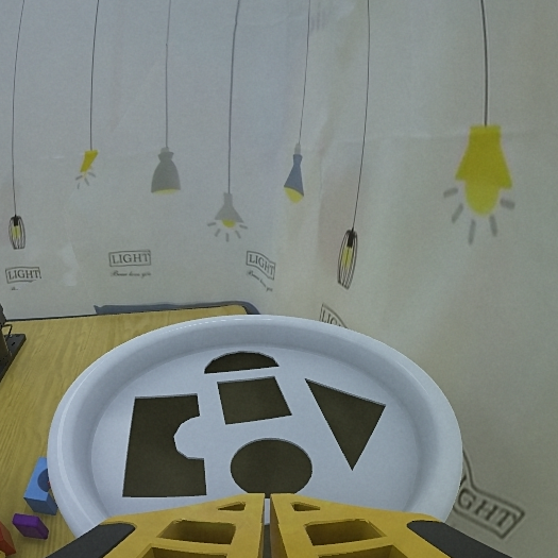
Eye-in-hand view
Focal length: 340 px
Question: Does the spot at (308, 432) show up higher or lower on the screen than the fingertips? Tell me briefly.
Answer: In the picture, the spot at (308, 432) appears higher than the fingertips.

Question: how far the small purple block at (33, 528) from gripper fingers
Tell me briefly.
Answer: My estimate: 31.0 cm.

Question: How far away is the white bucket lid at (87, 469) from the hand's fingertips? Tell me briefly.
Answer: 8.6 cm in a straight line.

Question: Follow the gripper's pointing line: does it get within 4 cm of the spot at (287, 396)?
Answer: yes

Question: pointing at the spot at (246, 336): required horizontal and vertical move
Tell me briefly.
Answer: I'd say 1.0 cm left and 1.2 cm up.

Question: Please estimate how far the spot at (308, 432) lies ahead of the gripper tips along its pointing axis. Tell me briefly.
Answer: Looks like 7.4 cm.

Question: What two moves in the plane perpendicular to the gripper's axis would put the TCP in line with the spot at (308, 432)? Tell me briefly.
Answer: Move the gripper 2.1 cm right and 1.8 cm down.

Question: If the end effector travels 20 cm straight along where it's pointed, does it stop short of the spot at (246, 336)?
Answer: no

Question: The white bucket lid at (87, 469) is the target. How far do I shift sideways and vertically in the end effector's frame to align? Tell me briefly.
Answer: Go 7.1 cm left and 2.4 cm down.

